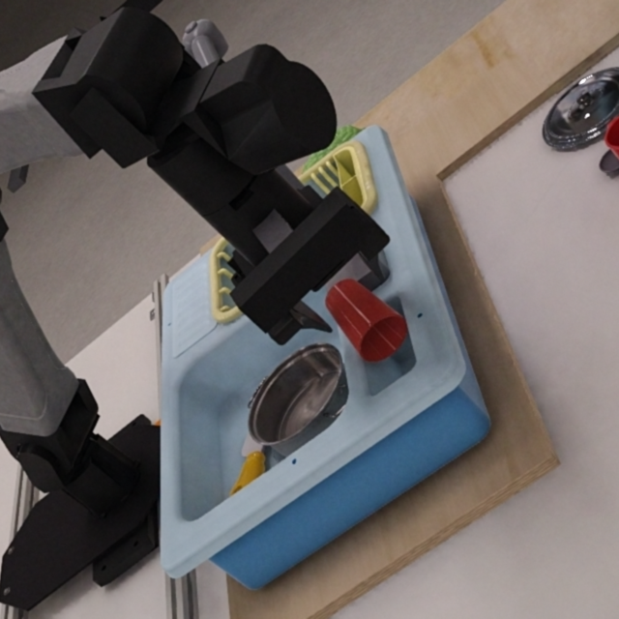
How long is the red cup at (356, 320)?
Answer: around 6.7 cm
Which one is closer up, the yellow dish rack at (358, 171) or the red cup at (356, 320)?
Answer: That's the red cup.
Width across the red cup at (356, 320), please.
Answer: I'd put it at 3.7 cm.
